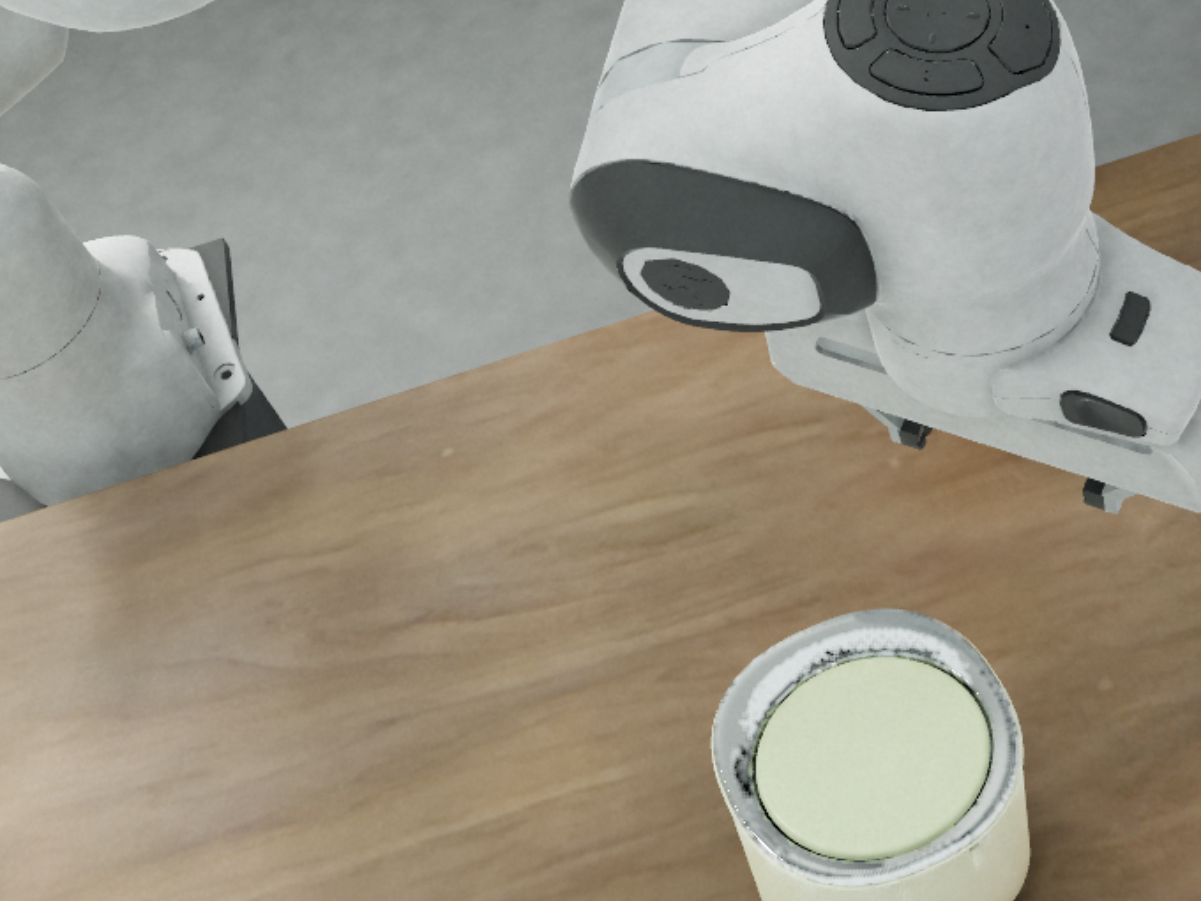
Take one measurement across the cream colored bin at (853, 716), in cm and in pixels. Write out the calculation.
True size ≈ 11.5 cm
Edges: (741, 841), (1022, 736)
Size in the image = sqrt((1022 - 741)^2 + (841 - 736)^2) = 300 px
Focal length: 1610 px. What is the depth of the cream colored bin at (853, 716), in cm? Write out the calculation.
Distance = focal length * true size / size in the image = 1610 * 11.5 / 300 = 61.7 cm
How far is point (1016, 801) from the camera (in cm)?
62.2
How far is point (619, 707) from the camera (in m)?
0.834
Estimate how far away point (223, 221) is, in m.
2.181
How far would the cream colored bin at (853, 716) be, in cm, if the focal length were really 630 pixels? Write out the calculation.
Distance = focal length * true size / size in the image = 630 * 11.5 / 300 = 24.1 cm
